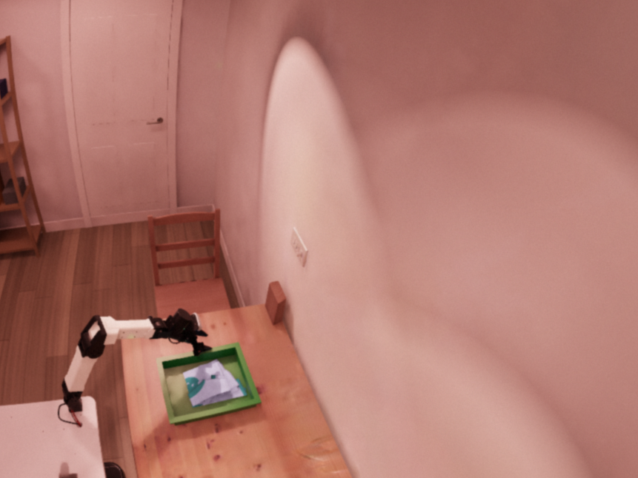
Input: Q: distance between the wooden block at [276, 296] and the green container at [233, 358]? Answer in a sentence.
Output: The distance of the wooden block at [276, 296] from the green container at [233, 358] is about 0.3 m.
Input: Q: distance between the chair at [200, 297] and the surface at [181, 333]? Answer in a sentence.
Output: The distance of the chair at [200, 297] from the surface at [181, 333] is about 0.9 m.
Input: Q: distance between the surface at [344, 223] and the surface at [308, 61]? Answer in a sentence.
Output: The distance of the surface at [344, 223] from the surface at [308, 61] is about 0.6 m.
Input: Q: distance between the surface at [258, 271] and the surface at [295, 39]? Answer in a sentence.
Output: The distance of the surface at [258, 271] from the surface at [295, 39] is about 1.3 m.
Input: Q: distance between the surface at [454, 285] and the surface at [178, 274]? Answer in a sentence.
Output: The distance of the surface at [454, 285] from the surface at [178, 274] is about 2.5 m.
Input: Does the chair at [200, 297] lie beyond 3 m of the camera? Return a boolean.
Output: false
